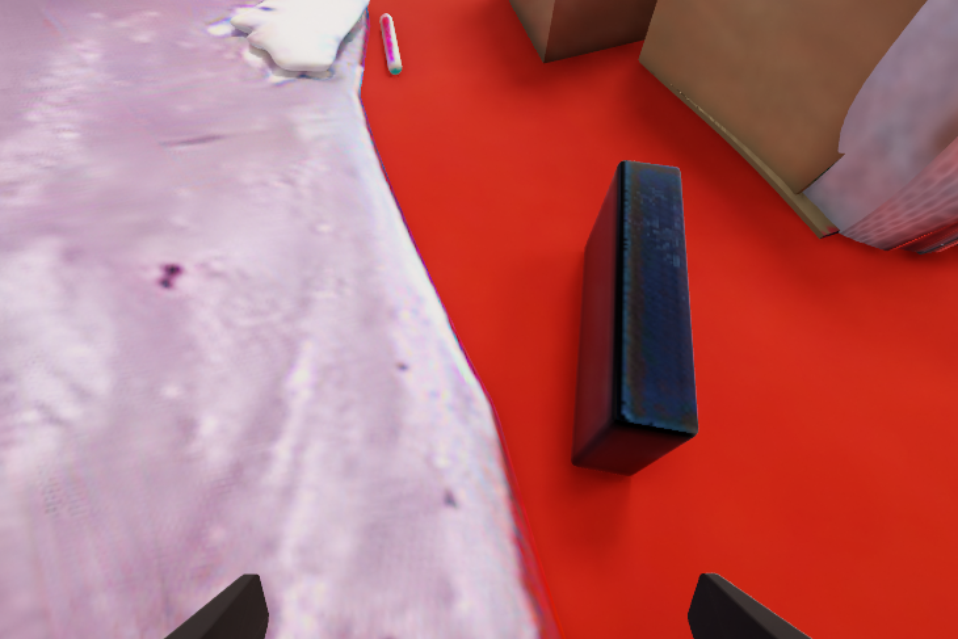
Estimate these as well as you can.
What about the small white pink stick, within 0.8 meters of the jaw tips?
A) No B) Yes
B) Yes
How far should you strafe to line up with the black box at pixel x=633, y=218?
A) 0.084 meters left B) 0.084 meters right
B) 0.084 meters right
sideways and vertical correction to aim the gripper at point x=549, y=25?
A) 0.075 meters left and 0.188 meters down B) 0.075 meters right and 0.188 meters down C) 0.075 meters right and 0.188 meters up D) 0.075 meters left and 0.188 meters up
C) 0.075 meters right and 0.188 meters up
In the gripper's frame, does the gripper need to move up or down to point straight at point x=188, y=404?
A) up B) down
B) down
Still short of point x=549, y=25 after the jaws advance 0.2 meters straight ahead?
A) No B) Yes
B) Yes
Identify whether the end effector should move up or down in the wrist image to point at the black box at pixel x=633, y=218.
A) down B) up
B) up
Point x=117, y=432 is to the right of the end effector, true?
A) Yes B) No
B) No
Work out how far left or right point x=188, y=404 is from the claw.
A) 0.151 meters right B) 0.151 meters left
B) 0.151 meters left
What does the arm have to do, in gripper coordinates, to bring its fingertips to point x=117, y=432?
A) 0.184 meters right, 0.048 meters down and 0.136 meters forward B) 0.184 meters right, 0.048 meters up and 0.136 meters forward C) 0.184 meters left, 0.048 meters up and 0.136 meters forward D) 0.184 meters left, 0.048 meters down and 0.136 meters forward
D) 0.184 meters left, 0.048 meters down and 0.136 meters forward
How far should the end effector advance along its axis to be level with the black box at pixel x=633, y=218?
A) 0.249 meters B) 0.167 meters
B) 0.167 meters
